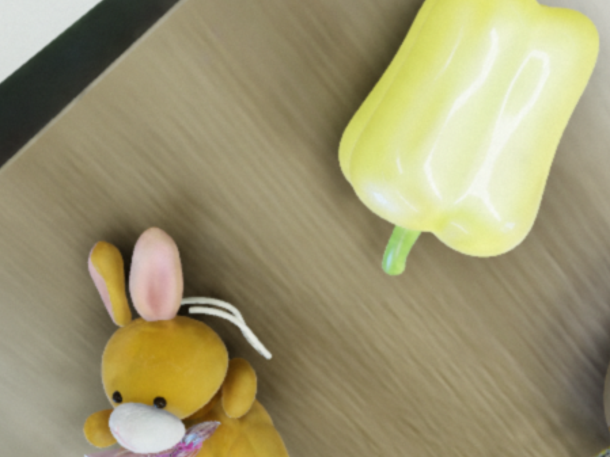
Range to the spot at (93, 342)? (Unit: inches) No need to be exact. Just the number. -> 9
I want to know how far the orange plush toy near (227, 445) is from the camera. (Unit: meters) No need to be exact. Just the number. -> 0.20
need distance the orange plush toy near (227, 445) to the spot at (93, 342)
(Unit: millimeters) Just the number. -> 53
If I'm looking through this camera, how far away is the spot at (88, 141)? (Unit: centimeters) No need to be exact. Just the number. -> 19
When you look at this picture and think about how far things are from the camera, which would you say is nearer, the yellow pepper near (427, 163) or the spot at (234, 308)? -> yellow pepper near (427, 163)
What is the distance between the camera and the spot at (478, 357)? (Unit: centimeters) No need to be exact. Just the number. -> 22
